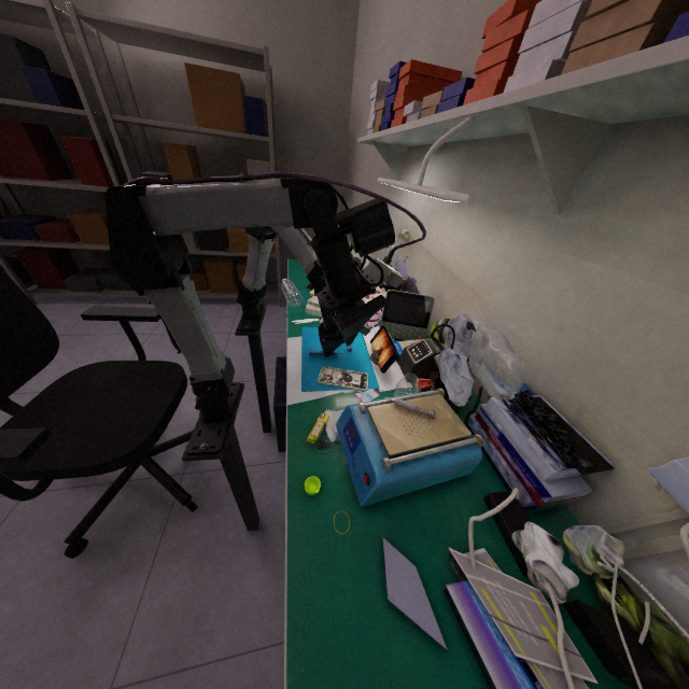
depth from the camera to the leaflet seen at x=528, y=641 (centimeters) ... 32
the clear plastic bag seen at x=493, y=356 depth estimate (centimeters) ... 53
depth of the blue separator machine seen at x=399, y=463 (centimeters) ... 44
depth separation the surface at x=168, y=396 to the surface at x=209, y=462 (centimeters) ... 28
